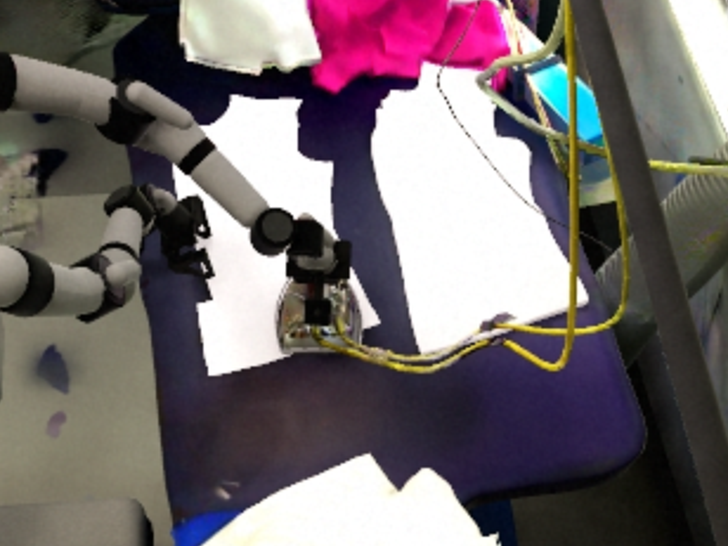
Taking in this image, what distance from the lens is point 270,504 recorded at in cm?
288.9

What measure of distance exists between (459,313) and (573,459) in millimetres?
340

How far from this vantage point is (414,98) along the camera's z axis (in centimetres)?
352.5

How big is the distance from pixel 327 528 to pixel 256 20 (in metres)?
1.11

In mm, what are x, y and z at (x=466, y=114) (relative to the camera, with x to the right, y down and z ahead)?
(188, -290, 3494)

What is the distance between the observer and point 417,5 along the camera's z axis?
11.691 feet

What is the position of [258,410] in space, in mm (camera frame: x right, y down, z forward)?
(-168, 219, 3045)

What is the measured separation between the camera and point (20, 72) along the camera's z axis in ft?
8.99

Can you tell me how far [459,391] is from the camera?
3.07m

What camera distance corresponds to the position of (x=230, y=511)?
2.91 m

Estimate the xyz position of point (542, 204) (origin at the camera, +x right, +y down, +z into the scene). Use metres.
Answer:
(0.315, -0.121, 3.357)

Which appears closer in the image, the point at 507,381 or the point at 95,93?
the point at 95,93

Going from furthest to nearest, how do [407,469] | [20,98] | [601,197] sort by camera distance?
[601,197] > [407,469] > [20,98]

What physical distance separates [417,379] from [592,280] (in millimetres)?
374

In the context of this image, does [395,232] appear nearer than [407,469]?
No

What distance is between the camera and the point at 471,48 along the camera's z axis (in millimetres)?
3540

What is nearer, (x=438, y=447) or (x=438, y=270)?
(x=438, y=447)

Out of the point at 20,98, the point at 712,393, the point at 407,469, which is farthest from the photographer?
the point at 407,469

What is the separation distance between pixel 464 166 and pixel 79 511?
0.98m

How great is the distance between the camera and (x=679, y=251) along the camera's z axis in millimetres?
3171

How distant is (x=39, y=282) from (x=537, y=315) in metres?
0.95

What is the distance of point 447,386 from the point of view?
307.9 cm

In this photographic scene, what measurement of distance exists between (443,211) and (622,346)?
395mm
